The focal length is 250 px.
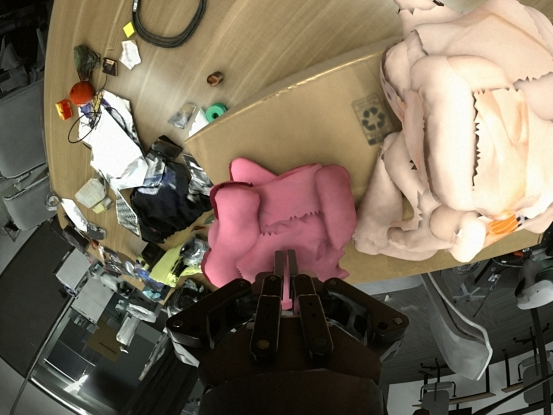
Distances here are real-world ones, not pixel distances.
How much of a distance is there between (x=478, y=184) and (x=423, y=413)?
0.14 m

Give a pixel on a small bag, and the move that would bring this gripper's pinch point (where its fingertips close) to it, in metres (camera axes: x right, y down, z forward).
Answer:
(188, 110), offset (-0.219, -0.277, 0.357)

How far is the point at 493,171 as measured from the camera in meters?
0.11

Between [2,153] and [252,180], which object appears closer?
[252,180]

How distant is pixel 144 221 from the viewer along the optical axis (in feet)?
2.69

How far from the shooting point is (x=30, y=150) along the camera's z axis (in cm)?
79.4

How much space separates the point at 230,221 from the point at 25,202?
1574mm

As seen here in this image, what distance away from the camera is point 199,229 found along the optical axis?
855 mm

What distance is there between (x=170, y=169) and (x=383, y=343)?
69.0 centimetres

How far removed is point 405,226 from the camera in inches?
8.97

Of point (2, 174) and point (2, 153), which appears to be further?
point (2, 174)

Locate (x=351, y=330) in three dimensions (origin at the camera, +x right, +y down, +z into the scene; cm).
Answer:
(4.5, 7.4, 13.5)

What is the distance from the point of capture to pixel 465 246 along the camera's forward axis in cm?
18.3

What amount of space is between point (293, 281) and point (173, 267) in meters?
0.81

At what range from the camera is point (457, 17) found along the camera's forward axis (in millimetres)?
121

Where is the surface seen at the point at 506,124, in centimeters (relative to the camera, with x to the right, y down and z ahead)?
(13.6, -4.9, 10.0)

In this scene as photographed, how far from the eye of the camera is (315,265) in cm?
22.0

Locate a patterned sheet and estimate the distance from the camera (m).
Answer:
[126, 215], 0.841 m

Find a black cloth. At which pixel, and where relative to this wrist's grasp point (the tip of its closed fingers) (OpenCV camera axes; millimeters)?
(183, 208), offset (-291, -40, 544)

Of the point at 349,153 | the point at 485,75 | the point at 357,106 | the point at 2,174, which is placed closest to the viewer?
the point at 485,75
